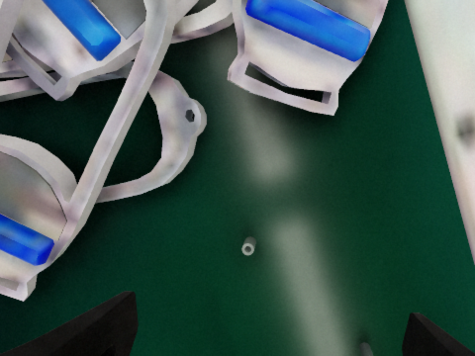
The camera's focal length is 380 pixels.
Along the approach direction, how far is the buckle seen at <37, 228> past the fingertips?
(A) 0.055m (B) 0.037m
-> (B)
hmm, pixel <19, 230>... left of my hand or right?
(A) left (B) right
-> (A)
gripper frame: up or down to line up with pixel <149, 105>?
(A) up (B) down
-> (A)
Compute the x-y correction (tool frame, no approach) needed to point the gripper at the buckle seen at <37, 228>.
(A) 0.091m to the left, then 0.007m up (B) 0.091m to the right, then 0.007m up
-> (A)
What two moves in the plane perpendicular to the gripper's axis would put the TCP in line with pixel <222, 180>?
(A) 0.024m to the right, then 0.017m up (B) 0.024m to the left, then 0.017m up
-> (B)
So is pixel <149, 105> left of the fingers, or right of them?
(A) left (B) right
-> (A)
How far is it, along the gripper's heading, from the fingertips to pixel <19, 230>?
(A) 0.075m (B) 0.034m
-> (B)
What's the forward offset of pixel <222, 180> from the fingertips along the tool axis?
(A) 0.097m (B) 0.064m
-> (B)
